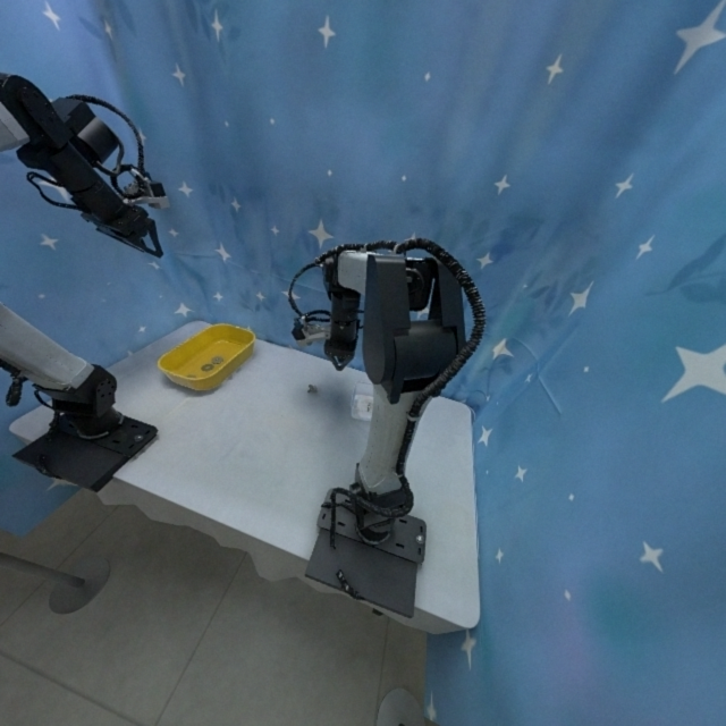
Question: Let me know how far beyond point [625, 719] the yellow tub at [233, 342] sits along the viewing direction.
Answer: by 626 mm

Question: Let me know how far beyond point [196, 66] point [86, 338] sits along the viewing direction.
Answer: by 145 mm

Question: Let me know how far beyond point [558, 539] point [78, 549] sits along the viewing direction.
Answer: by 610 mm

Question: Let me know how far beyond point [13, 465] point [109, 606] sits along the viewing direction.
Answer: by 278 mm

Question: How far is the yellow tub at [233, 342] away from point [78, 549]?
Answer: That's roughly 1015 mm.

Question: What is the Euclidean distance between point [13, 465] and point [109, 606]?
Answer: The distance is about 661 mm.

